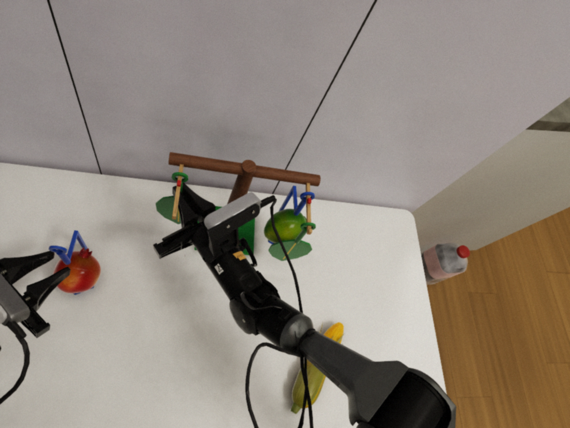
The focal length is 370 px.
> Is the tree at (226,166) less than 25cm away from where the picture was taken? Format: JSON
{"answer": false}
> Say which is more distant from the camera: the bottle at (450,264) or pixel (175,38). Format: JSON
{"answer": "bottle at (450,264)"}
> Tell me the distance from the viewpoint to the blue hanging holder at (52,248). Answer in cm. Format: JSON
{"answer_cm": 56.9}
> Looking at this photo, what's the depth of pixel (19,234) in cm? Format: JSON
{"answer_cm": 72.8}
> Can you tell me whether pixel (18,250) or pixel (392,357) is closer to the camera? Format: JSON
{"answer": "pixel (18,250)"}
